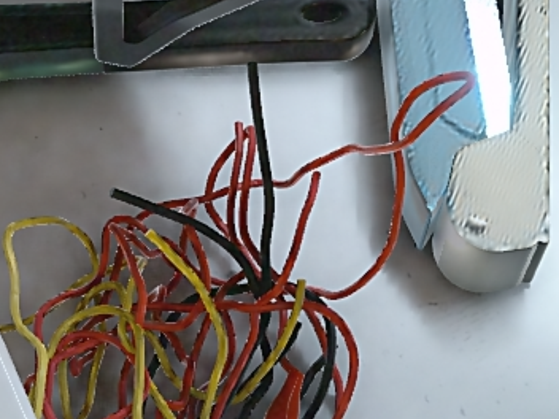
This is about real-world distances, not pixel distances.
| measured distance pixel <188, 175> to pixel <40, 78> | 2.7 inches. |
| depth of pixel <150, 138> | 24.4 inches. |
| camera-to-pixel <56, 121> distance | 24.5 inches. |
| pixel <450, 364> depth estimate | 23.1 inches. |
| distance camera to pixel <40, 78> | 24.8 inches. |
| depth at pixel <188, 175> | 24.2 inches. |
| est. distance pixel <56, 121> to pixel <450, 364> | 6.8 inches. |
| distance camera to pixel <181, 283> | 23.4 inches. |
